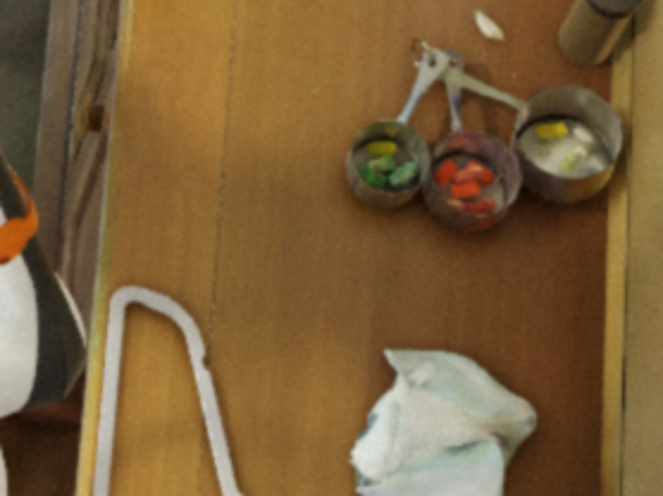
The camera depth at pixel (409, 20) is two hundred eighty-nine centimetres.
The metal measuring cups located at (590, 103) appears at a camera distance of two hundred eighty-six centimetres.
Along the camera's viewing axis, pixel (606, 473) is two hundred seventy-four centimetres out.
The z-distance from the camera to the light blue cloth located at (428, 418) is two hundred seventy-two centimetres.
Along the camera's viewing axis, the spice jar located at (583, 46) is two hundred eighty-eight centimetres out.
The z-distance from the camera to pixel (389, 308) is two hundred seventy-eight centimetres.
The z-distance from the camera to pixel (287, 182) is two hundred eighty-one centimetres.
From the look of it, pixel (363, 325) is two hundred seventy-seven centimetres from the camera.
